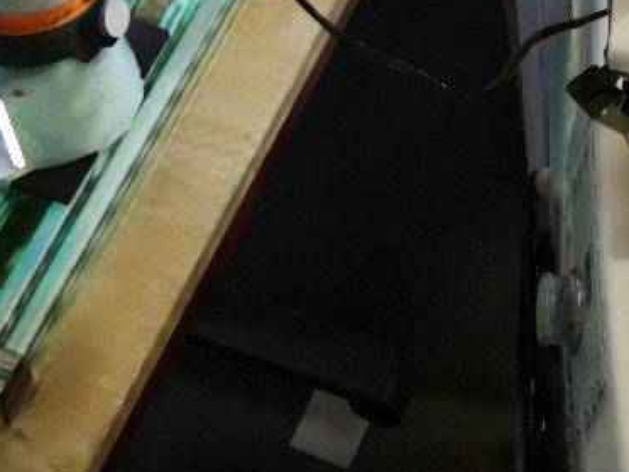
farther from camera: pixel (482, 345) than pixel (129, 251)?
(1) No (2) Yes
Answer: (2) Yes
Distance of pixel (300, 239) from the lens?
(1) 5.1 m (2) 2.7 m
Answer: (2) 2.7 m
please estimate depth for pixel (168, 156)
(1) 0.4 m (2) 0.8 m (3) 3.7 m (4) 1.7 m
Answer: (4) 1.7 m
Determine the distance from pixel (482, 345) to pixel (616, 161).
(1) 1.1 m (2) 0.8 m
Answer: (1) 1.1 m
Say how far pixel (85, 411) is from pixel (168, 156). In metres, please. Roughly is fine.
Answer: 0.2 m
